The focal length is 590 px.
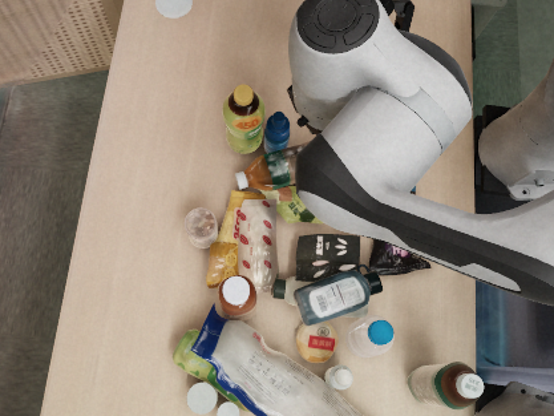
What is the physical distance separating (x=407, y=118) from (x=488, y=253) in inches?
5.56

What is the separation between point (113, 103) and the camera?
110.4cm

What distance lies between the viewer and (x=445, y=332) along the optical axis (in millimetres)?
1012

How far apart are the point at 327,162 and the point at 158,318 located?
598 millimetres

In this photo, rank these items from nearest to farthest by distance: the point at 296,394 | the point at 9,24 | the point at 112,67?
the point at 296,394
the point at 112,67
the point at 9,24

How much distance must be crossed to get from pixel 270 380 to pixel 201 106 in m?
0.519

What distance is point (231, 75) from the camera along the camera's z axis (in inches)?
44.52

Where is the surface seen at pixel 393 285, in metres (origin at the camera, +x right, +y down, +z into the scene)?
(0.201, 0.132, 1.031)

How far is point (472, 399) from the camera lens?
2.608 ft

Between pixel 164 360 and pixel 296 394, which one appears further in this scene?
pixel 164 360

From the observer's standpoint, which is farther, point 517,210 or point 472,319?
point 472,319

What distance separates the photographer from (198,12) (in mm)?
1166

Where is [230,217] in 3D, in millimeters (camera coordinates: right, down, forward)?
(-80, 16, 1018)

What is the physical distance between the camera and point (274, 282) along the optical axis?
1.013 meters

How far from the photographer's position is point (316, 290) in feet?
3.095

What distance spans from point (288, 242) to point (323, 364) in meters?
0.213

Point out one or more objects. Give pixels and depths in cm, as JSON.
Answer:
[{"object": "dark bottle", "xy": [330, 298], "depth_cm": 94.0}, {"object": "clear bottle", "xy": [360, 327], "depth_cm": 89.3}, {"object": "white snack packet", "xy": [254, 258], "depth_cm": 98.3}, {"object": "white plastic bag", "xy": [306, 395], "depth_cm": 89.0}, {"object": "green bottle", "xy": [243, 128], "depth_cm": 96.4}]

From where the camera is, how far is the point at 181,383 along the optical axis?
97.0 cm
